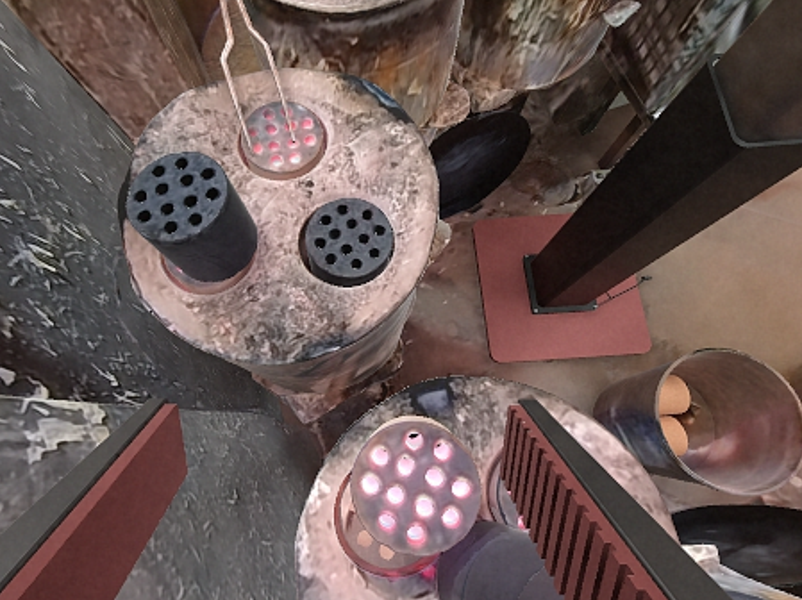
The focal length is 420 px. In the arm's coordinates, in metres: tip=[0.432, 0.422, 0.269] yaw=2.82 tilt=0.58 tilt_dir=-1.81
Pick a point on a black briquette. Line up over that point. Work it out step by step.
Black briquette: pixel (192, 208)
Going straight down, the gripper lands at: (367, 432)
Offset right in the picture: about -0.160 m
Offset up in the picture: about 0.202 m
Picture right, in the arm's axes = (cos(yaw), sin(yaw)) = (cos(2.82), sin(2.82)) = (-0.949, 0.316)
Picture up, in the arm's axes = (-sin(yaw), cos(yaw)) = (-0.316, -0.949)
Move = offset right * picture right + offset up * picture up = -0.160 * (-0.949, 0.316) + 0.202 * (-0.316, -0.949) = (0.088, -0.242) m
Target = tip + move = (0.432, 0.422) + (0.088, -0.242) = (0.520, 0.180) m
Length of the move = sqrt(0.088^2 + (-0.242)^2) = 0.258 m
Lined up before the move (within 0.02 m)? 0.258 >= 0.02, so no
